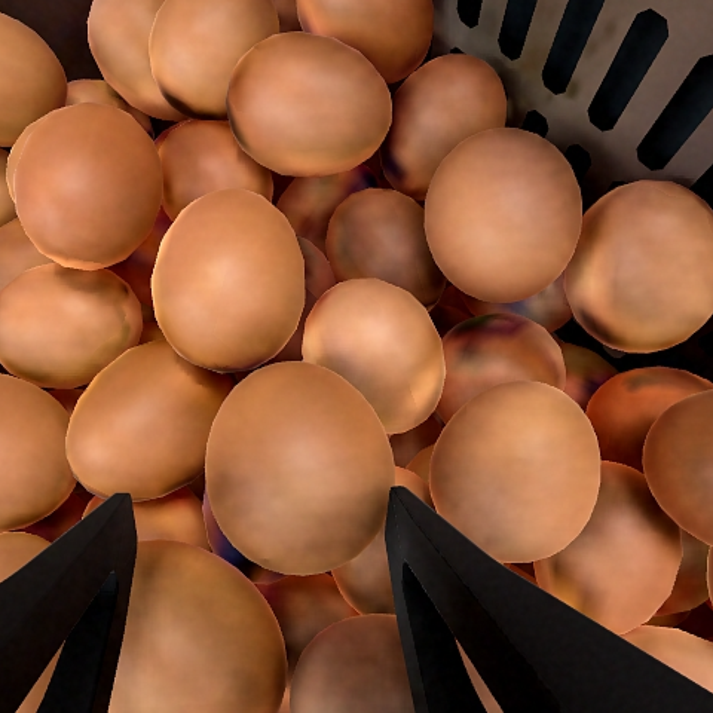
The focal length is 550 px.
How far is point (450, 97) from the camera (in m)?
0.164
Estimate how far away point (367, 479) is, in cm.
11.1
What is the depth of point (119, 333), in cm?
16.9
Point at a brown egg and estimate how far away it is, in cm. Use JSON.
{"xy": [275, 462], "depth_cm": 10.7}
